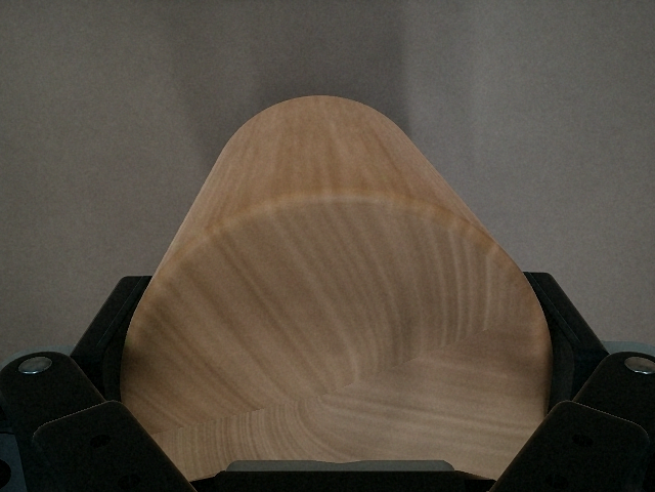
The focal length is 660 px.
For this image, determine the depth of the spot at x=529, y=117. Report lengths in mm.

Around 254 millimeters

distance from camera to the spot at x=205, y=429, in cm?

Around 12.3 centimeters

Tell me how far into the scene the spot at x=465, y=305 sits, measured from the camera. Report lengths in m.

Around 0.116 meters

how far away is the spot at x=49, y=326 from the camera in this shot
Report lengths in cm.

Around 29.5 centimeters

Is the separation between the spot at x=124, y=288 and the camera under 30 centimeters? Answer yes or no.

Yes

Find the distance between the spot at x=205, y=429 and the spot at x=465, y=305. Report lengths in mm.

Around 53 millimeters

